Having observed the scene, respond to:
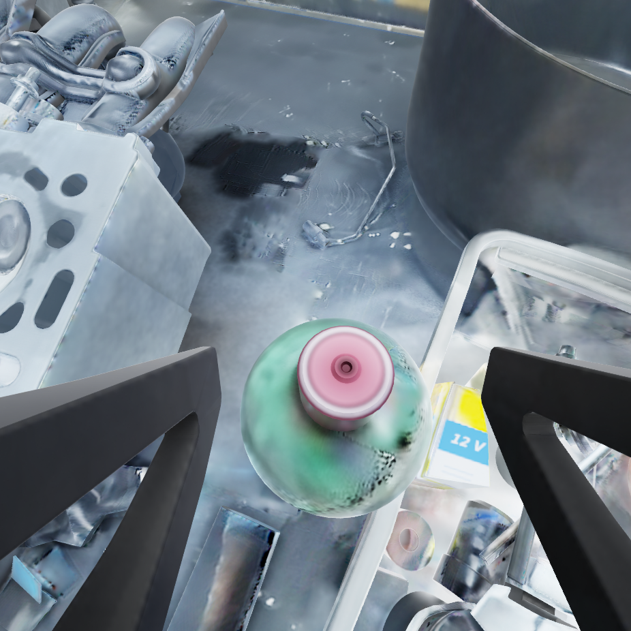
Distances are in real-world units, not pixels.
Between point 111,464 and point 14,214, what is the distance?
200 mm

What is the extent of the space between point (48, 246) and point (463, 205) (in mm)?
289

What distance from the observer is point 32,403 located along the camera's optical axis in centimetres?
3.2

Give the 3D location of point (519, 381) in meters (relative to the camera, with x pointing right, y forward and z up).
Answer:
(0.038, 0.064, -0.012)

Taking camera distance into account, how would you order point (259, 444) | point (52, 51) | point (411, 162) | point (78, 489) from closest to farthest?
point (78, 489)
point (259, 444)
point (52, 51)
point (411, 162)

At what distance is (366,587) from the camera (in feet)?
0.540

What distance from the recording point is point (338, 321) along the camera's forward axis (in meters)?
0.129

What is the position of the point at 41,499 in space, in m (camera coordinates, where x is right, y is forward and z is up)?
(-0.023, 0.029, -0.015)

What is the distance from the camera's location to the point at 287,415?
0.106 metres

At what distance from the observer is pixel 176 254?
23.3cm

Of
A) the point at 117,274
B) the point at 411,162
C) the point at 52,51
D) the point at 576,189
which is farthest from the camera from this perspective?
the point at 411,162

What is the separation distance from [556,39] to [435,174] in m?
0.316

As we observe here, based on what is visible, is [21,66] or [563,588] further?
[21,66]

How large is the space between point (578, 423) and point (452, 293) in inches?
7.52

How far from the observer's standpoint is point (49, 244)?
166mm

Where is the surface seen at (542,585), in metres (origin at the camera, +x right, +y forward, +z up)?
(0.146, 0.227, -0.172)

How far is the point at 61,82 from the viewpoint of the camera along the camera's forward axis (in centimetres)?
24.2

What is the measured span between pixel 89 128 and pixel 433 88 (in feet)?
0.843

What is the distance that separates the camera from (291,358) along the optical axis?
115 mm

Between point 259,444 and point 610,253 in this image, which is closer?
point 259,444

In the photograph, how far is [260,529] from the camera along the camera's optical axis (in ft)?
0.857

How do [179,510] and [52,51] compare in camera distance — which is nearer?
[179,510]

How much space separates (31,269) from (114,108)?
0.123m
